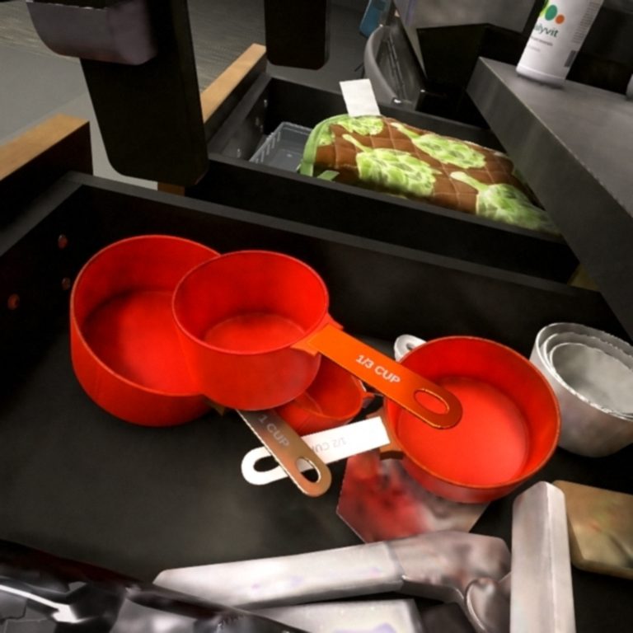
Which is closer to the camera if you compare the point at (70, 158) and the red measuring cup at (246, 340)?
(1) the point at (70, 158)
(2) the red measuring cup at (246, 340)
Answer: (2) the red measuring cup at (246, 340)
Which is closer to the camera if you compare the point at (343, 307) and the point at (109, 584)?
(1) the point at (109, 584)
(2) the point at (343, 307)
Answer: (1) the point at (109, 584)
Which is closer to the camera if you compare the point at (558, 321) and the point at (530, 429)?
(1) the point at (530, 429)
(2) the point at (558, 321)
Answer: (1) the point at (530, 429)
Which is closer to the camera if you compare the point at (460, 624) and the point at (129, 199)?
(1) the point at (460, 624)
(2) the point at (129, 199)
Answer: (1) the point at (460, 624)
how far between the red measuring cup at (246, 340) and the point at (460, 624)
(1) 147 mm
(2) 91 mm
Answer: (1) 147 mm
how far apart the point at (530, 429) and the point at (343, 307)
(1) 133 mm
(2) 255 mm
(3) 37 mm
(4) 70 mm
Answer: (1) 133 mm
